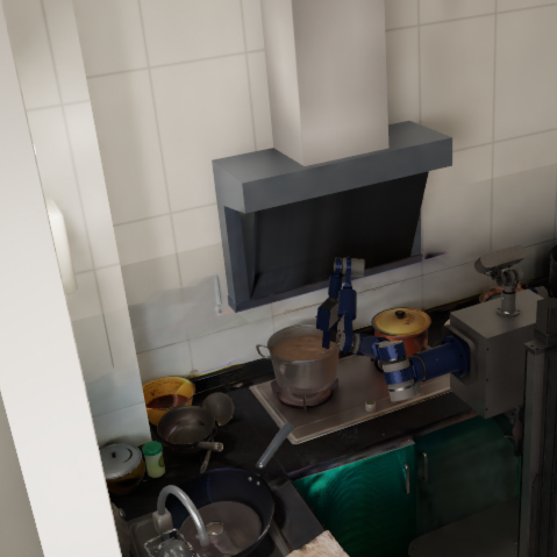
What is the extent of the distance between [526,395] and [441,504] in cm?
86.1

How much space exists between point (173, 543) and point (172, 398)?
0.986 meters

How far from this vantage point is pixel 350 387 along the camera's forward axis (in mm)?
3061

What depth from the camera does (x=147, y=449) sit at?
267.1 centimetres

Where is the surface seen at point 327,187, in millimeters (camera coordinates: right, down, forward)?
(158, -293, 2713)

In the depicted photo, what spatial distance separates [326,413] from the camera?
9.616 feet

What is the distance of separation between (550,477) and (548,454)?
0.235 feet

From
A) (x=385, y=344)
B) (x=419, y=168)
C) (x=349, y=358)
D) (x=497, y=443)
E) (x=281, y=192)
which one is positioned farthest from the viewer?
(x=349, y=358)

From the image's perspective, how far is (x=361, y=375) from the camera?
313.2cm

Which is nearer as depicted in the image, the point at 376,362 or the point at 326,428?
the point at 326,428

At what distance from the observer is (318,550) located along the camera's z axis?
91.98 inches

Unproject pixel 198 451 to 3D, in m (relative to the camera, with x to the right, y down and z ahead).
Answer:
(-0.263, 0.568, 2.779)

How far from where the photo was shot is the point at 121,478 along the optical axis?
2.587 meters

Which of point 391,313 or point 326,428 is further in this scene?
point 391,313

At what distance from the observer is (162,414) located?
9.507ft

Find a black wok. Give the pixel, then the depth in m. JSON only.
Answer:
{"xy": [209, 484], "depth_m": 2.574}

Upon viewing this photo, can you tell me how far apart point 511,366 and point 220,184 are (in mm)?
1108

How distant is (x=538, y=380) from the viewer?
2259 mm
